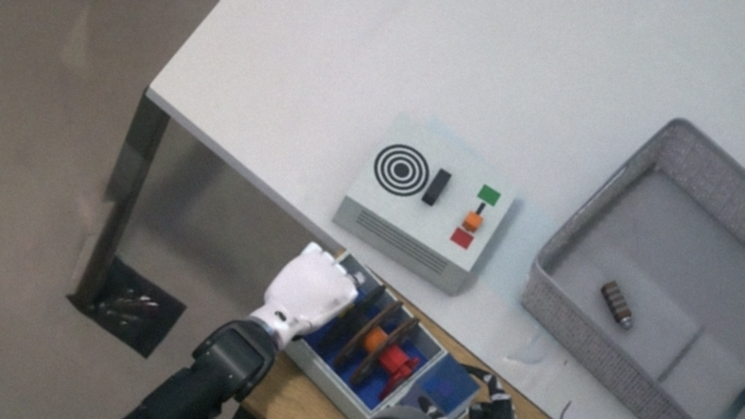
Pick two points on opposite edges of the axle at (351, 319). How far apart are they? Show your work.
Real size ~ 10.7 cm
Endpoints: (320, 349), (387, 287)
Size in the image = sqrt((387 - 320)**2 + (349 - 287)**2) = 91 px
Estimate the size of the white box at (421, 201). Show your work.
Real size ~ 17.1 cm
Endpoints: (364, 165), (486, 242)
Size in the image = sqrt((486 - 364)**2 + (242 - 165)**2) = 144 px
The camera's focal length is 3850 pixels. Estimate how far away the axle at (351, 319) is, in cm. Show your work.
Depth = focal length * real size / size in the image = 3850 * 10.7 / 91 = 452.7 cm
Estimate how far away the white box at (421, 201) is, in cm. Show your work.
Depth = focal length * real size / size in the image = 3850 * 17.1 / 144 = 457.2 cm
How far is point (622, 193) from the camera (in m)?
4.716
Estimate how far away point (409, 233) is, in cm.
455.8
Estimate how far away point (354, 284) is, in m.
4.419
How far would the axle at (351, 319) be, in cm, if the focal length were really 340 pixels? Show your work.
Depth = focal length * real size / size in the image = 340 * 10.7 / 91 = 40.0 cm
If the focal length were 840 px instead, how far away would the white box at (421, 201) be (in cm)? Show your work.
Depth = focal length * real size / size in the image = 840 * 17.1 / 144 = 99.8 cm
